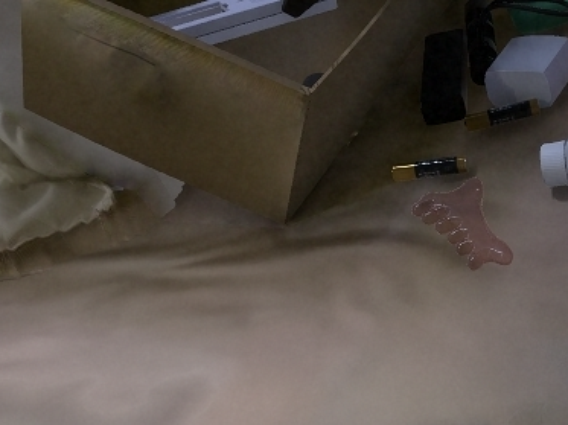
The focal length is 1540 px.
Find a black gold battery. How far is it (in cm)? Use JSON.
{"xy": [530, 110], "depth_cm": 91.2}
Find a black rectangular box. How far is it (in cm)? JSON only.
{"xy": [437, 79], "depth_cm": 95.1}
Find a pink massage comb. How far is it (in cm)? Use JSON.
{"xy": [456, 218], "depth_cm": 84.4}
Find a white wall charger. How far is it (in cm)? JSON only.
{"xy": [555, 63], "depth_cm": 91.6}
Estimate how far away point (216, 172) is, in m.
0.908
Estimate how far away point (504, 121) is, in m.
0.917
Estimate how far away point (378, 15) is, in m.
0.884
